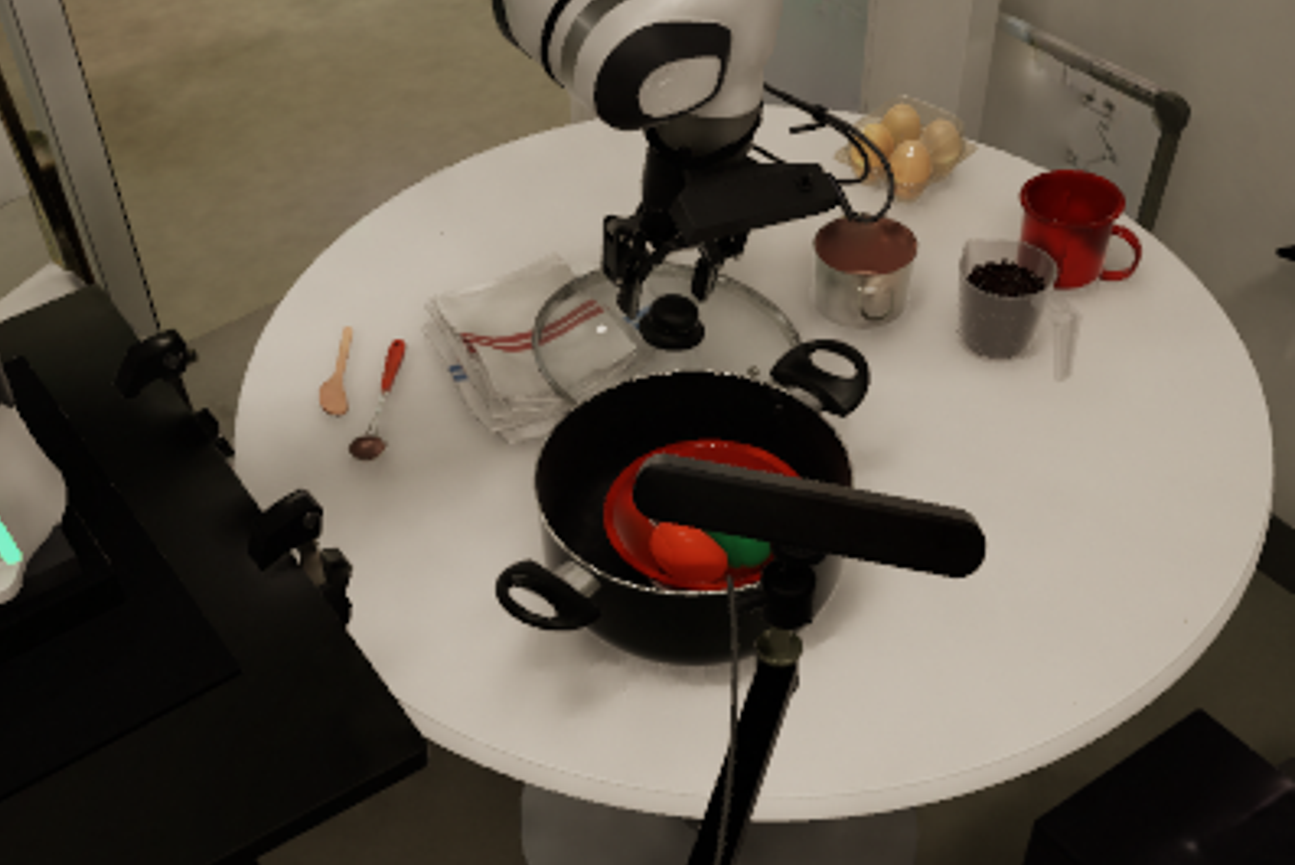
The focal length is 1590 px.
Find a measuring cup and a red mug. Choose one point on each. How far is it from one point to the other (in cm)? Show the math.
Measuring cup: at (993, 321), depth ≈ 139.0 cm
Red mug: at (1051, 204), depth ≈ 150.7 cm
Gap across the image ≈ 15.5 cm
Depth gap = 150.7 - 139.0 = 11.7 cm
Total distance = √(gap across the image² + depth gap²) = √(15.5² + 11.7²) = 19.4 cm
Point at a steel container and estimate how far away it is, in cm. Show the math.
Position in the image: (849, 285)
Edges: (812, 272), (913, 272)
Span in the image = 913 - 812 = 101 px
Real span ≈ 8.9 cm
Distance = focal length · real span / span in the image = 1590 · 8.9 / 101 = 140.1 cm
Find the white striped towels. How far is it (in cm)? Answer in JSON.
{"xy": [497, 334], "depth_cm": 146.9}
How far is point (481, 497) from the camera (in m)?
1.372
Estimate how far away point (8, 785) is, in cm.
99.0
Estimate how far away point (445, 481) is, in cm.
139.0
